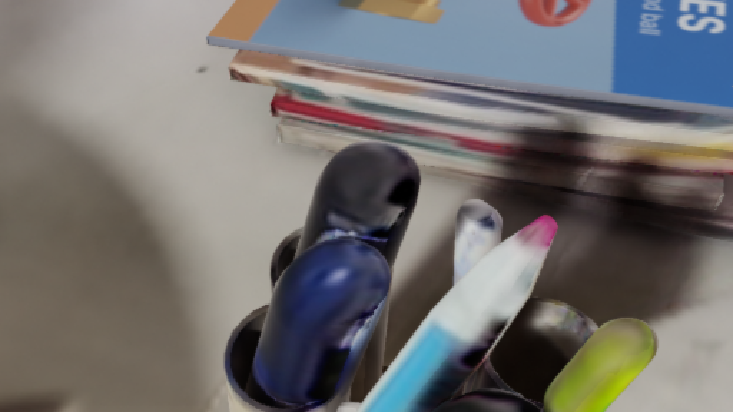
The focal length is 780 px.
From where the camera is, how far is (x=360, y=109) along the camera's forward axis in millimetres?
341

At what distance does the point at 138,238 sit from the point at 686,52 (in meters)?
0.241

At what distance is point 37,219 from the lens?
325 millimetres

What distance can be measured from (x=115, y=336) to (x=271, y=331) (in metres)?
0.162

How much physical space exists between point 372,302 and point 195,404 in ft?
0.513

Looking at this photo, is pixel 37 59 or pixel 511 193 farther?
pixel 37 59

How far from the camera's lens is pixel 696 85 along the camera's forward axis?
0.314 metres

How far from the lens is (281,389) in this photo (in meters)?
0.156

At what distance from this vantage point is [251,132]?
0.365 metres

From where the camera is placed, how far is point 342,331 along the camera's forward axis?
0.139 meters

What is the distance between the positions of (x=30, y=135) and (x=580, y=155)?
246 millimetres

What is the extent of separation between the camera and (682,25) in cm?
34.2

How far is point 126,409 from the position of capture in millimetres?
271

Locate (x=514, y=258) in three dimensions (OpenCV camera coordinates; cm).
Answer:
(2.3, 0.8, 12.2)

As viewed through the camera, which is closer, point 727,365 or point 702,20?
point 727,365

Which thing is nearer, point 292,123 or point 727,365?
point 727,365

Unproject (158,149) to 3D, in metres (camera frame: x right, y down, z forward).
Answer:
(-0.095, -0.026, 0.355)
